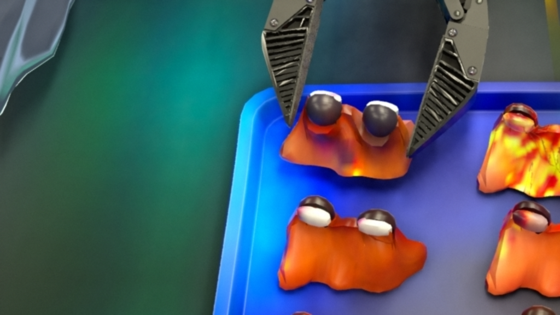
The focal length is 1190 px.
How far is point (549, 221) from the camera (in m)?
0.610
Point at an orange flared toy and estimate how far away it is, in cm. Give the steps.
Pixel: (383, 151)
Opposite edges: (342, 176), (354, 107)
Size in pixels = √((354 - 342)² + (176 - 107)²) = 70 px
Actual size ≈ 4.0 cm
Depth = focal length × actual size / size in pixels = 1190 × 4.0 / 70 = 68.0 cm
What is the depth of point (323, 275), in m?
0.639
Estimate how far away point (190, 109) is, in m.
0.746
